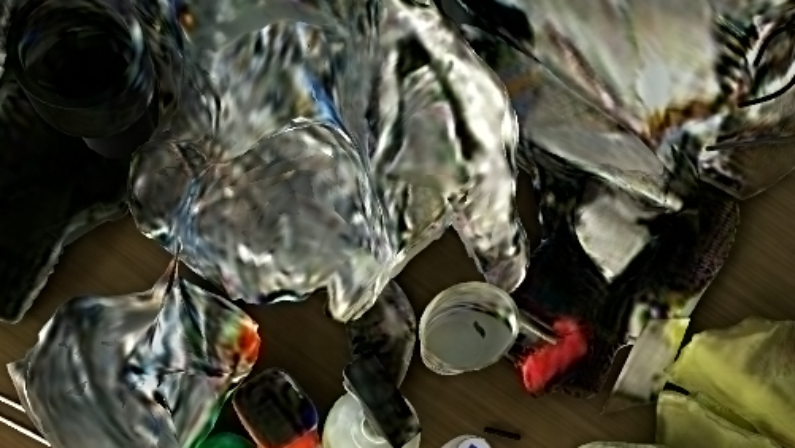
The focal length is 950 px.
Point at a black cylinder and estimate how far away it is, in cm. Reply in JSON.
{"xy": [86, 11], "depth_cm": 65.6}
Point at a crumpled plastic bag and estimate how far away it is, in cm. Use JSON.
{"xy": [432, 104], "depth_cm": 74.1}
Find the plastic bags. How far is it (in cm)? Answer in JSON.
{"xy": [288, 99], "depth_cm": 65.6}
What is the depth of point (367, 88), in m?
0.728
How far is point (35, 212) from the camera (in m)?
0.723
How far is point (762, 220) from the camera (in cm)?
85.3
